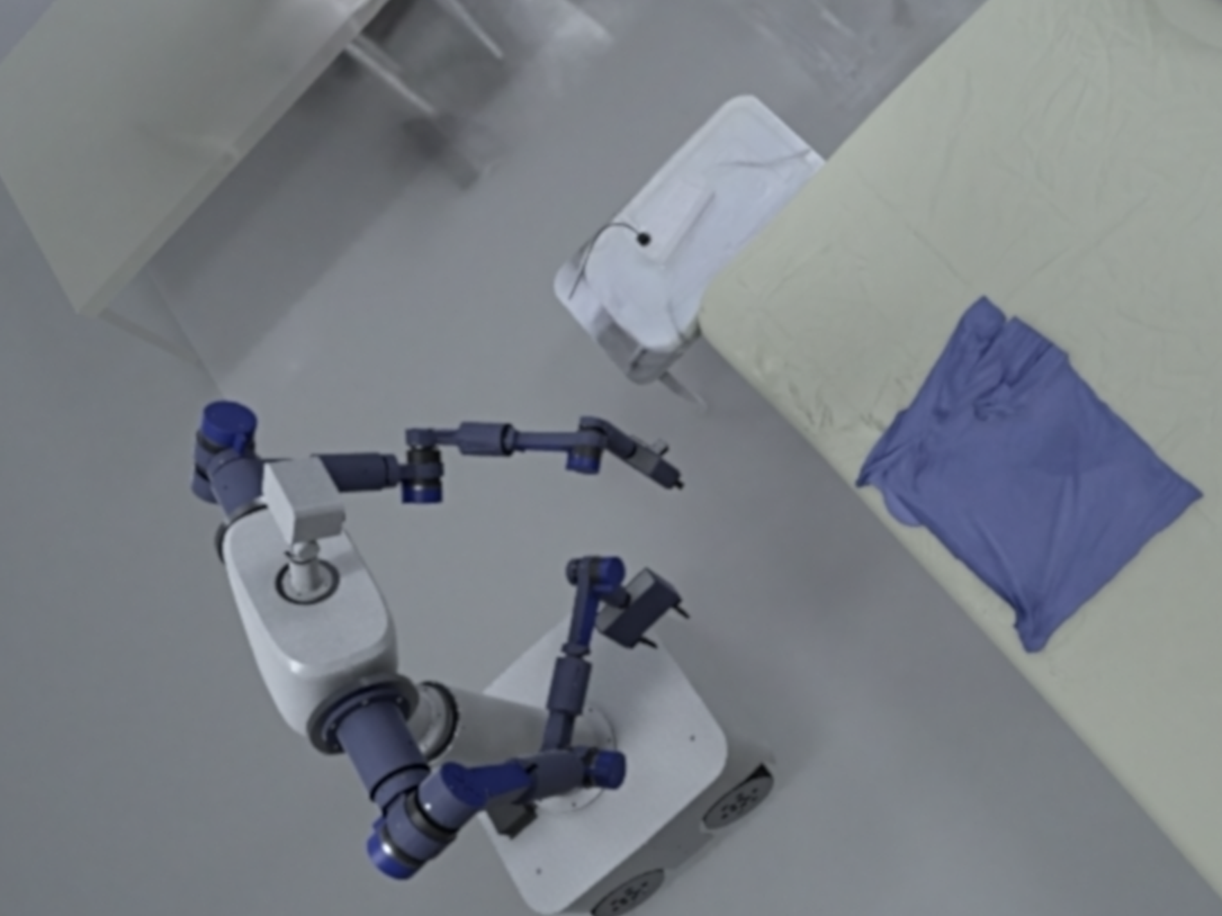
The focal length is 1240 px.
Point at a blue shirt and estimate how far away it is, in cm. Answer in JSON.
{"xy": [1033, 472], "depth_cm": 234.9}
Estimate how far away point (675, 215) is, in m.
2.989
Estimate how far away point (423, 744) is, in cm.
227.8
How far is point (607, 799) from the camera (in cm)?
271.2
